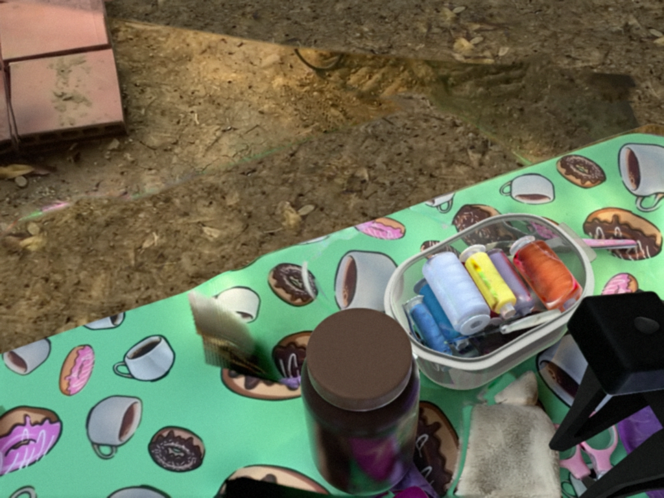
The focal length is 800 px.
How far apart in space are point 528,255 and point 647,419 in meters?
0.150

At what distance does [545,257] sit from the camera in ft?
2.046

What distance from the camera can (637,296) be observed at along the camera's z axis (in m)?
0.365

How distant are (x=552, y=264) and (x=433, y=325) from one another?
0.103 m

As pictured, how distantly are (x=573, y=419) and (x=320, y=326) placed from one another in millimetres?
159

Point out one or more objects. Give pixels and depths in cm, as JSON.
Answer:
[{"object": "yellow thread spool", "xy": [478, 270], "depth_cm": 62.7}, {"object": "orange thread spool", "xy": [561, 288], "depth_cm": 60.6}, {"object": "white thread spool", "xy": [450, 285], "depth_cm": 60.4}]

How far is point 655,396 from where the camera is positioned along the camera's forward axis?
0.402 metres

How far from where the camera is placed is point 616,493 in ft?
1.446

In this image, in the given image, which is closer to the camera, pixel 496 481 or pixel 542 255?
pixel 496 481

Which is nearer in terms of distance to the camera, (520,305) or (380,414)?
(380,414)

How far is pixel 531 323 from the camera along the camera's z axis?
607 mm

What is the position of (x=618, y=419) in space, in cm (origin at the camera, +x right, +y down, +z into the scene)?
(16.7, 9.9, 46.5)

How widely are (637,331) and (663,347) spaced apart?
12 mm

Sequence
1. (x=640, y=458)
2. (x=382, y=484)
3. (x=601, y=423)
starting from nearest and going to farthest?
(x=640, y=458), (x=601, y=423), (x=382, y=484)

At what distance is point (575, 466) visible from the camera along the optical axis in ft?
1.890

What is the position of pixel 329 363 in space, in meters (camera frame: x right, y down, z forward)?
(-0.001, 0.069, 0.485)

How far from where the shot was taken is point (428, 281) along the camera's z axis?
2.049 ft

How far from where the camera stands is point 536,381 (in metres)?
0.620
